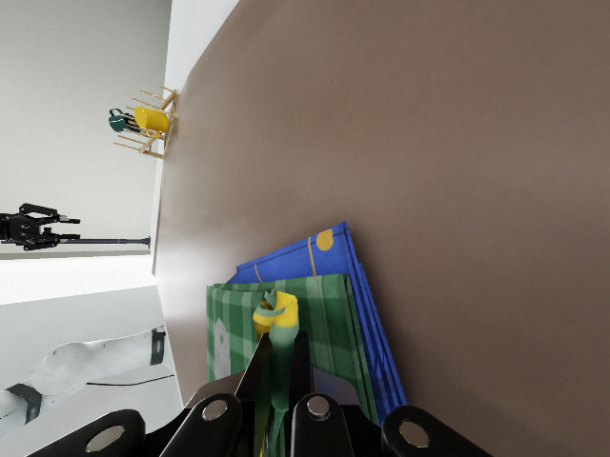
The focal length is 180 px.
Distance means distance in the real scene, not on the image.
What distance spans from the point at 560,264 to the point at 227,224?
31.6 cm

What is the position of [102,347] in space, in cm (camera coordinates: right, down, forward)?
(-63.5, 37.5, 57.4)

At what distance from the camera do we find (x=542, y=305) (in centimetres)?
7.1

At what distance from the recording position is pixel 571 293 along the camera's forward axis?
0.067 meters

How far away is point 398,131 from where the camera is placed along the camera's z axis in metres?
0.113

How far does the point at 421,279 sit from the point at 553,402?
0.056 metres

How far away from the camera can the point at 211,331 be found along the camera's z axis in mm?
220

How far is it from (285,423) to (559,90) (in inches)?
8.20

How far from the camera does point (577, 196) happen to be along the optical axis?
67mm

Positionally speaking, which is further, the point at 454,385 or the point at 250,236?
the point at 250,236

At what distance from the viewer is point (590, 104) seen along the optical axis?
2.59 inches

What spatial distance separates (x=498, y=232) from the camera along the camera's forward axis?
80 millimetres

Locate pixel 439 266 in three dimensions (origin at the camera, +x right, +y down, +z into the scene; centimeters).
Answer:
(7.0, 1.9, 9.4)

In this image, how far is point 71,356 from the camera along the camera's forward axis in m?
0.501

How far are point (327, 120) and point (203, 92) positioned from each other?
453 mm

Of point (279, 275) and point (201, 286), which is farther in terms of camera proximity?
point (201, 286)

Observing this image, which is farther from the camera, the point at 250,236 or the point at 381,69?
the point at 250,236
